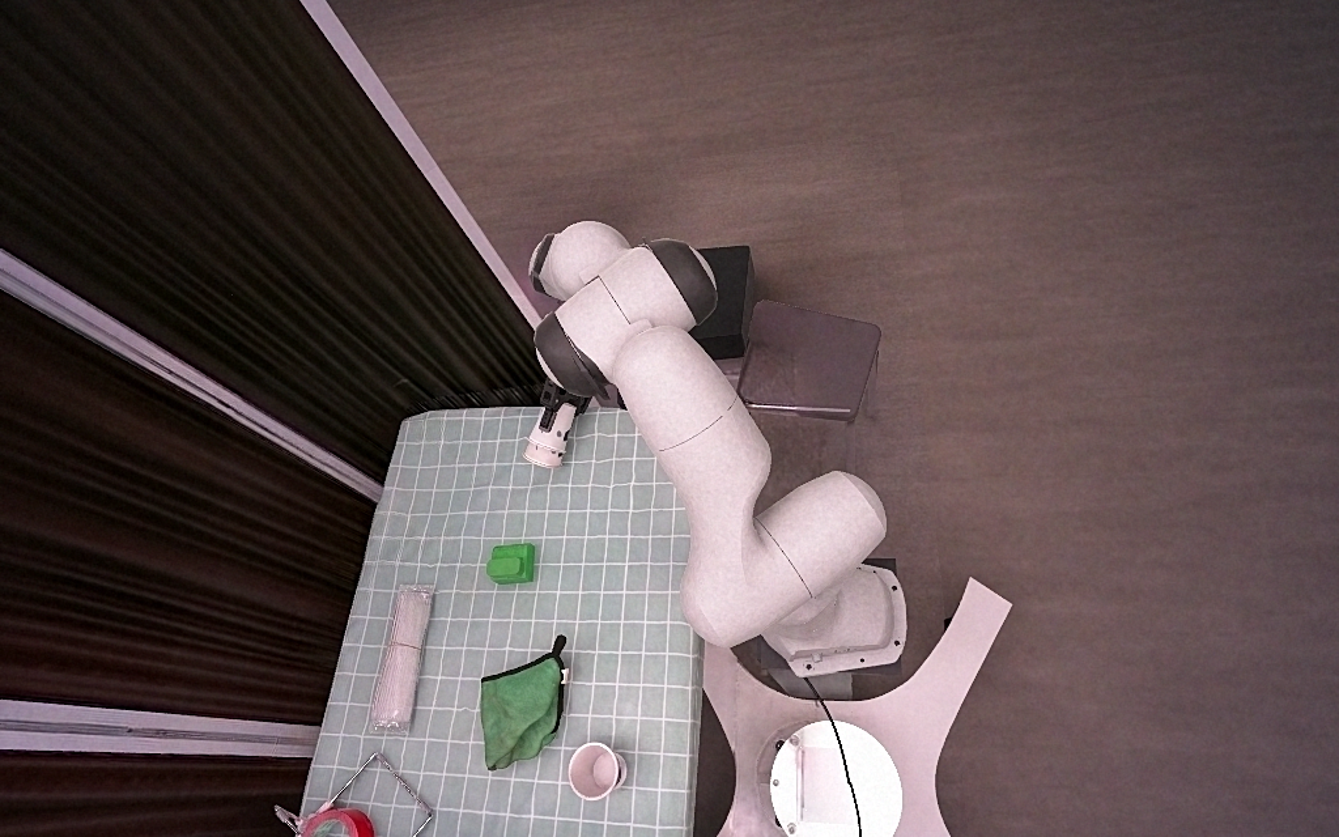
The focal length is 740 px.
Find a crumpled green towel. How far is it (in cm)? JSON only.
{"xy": [530, 718], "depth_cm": 112.1}
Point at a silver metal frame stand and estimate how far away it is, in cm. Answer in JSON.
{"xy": [424, 806], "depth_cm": 114.2}
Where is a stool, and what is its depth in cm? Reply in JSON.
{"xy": [823, 368], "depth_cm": 157.2}
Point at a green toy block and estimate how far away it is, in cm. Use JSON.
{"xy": [521, 557], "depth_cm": 125.1}
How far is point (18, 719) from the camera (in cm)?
91.8
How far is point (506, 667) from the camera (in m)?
1.217
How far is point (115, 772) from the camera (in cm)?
105.4
